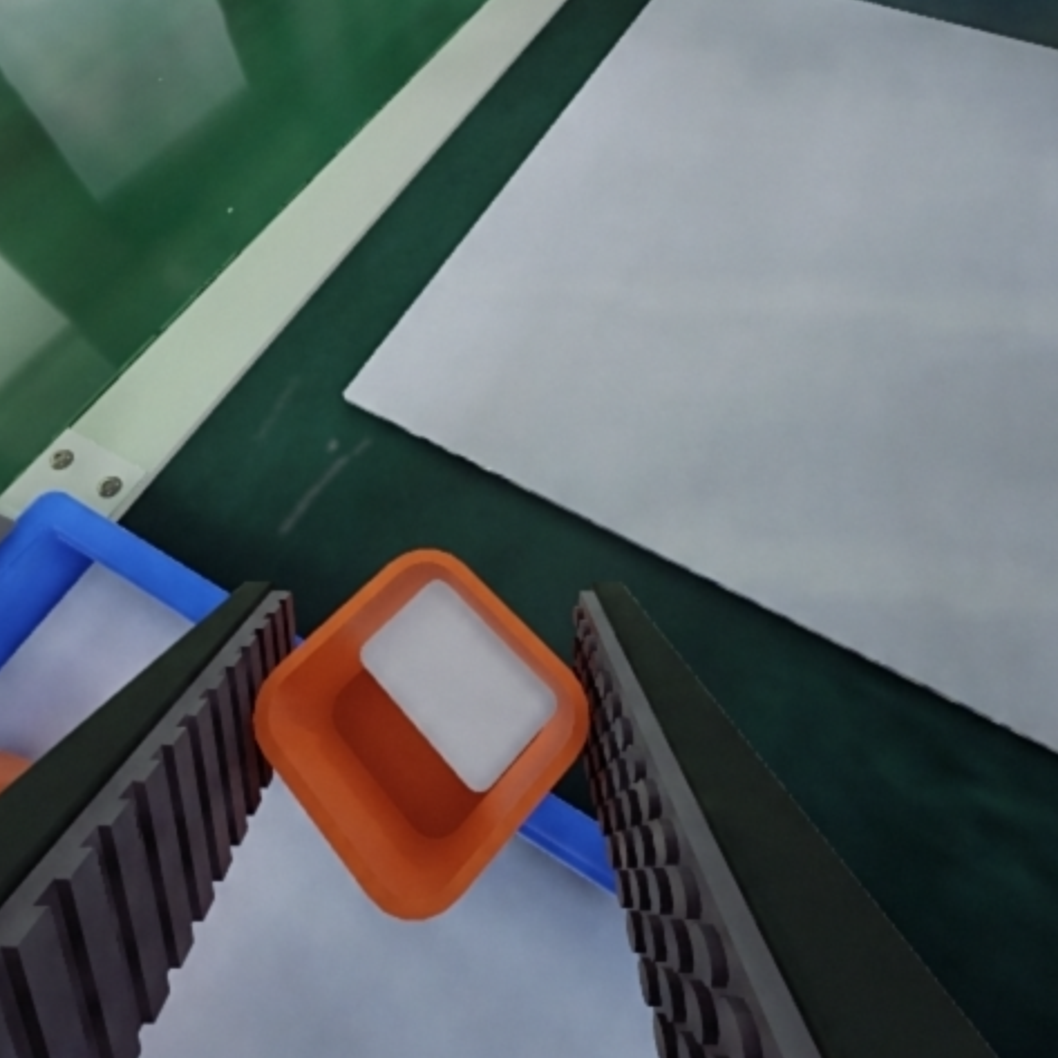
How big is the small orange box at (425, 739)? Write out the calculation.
Actual size ≈ 3.3 cm
Edges: (316, 631), (516, 830)
Size in the image = √((516 - 316)² + (830 - 631)²) = 282 px
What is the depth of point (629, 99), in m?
0.282
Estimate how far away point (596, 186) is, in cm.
25.3
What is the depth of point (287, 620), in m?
0.077
